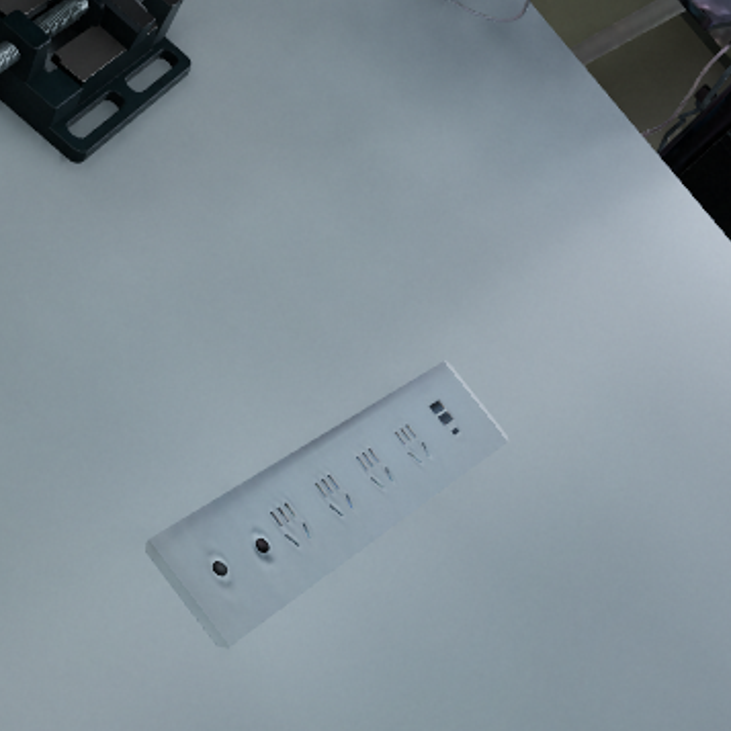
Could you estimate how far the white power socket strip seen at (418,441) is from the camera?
34 inches

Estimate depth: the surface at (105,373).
30 inches

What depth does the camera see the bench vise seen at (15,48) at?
32 inches

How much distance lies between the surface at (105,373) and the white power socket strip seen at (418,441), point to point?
8 inches

